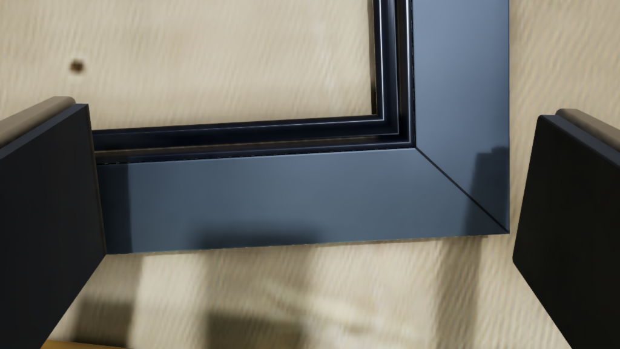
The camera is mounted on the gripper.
If you measured straight from the surface at (154,182) to the surface at (296,20) with a ruler, what would you get? [inches] Leave out the unit.
1.9

the camera and the surface at (373,71) less than 2 inches apart? Write 1 for yes and 0 for no.
0

What distance is the surface at (165,229) from the camera at? [inches] Leave out the unit.
4.8

Where along the depth axis is the surface at (296,20), counting from the camera? [inches] Leave out the unit.
5.0

What's the spatial distance between the surface at (165,229) and the surface at (396,336)? [inches] Leave out the unit.
2.5

Find the depth of the surface at (396,336). [inches] Leave out the unit.
5.4

Find the depth of the surface at (399,215). [inches] Leave out the unit.
4.7

